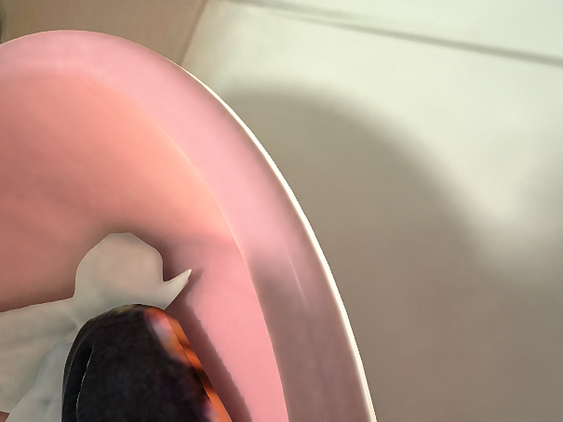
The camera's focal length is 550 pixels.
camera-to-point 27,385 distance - 30 cm
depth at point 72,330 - 30 cm
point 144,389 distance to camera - 23 cm
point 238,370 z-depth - 26 cm
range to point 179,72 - 15 cm
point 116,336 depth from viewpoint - 25 cm
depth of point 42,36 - 19 cm
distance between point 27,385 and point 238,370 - 13 cm
